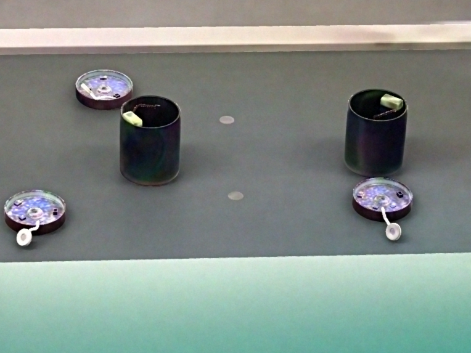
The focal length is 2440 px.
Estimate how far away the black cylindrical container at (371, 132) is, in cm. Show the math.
Real size ≈ 6.1 cm
Edge pixels: (345, 130), (405, 135)
Apparent size = √((405 − 345)² + (135 − 130)²) = 60 px
Depth = focal length × real size / apparent size = 2440 × 6.1 / 60 = 248.1 cm
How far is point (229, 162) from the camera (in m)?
2.529
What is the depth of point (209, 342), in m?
2.273
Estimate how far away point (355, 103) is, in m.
2.520
